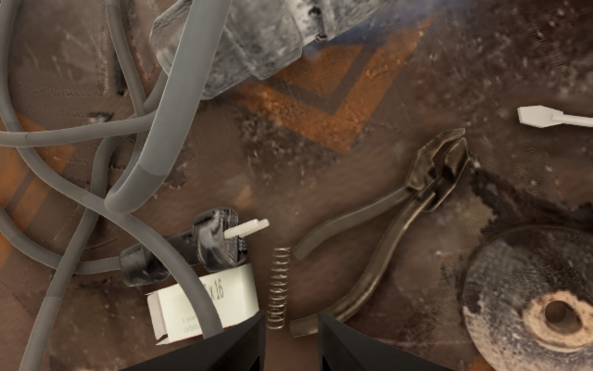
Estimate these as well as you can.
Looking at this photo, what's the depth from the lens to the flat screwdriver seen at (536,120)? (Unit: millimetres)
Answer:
128 mm.
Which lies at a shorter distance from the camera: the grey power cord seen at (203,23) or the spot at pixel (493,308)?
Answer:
The grey power cord seen at (203,23).
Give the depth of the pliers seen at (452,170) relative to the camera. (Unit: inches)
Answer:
5.1 in.
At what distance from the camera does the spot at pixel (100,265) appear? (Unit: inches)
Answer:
6.3 in.
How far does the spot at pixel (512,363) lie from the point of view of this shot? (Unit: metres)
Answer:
0.122 m.
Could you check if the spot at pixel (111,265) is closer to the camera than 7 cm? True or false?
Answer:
False.
